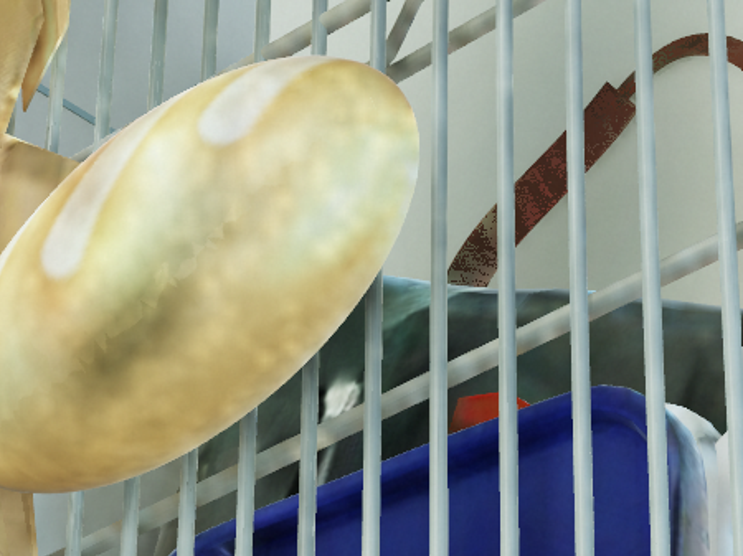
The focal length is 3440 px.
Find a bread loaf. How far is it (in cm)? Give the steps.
Position in the image: (170, 286)
Endpoints: (74, 170), (285, 381)
Apparent size = √((285 - 74)² + (381 - 170)²) = 298 px
Real size ≈ 6.8 cm
Distance = focal length · real size / apparent size = 3440 · 6.8 / 298 = 78.5 cm
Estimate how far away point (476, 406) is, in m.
1.702
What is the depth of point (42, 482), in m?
0.804
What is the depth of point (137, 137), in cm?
77.1
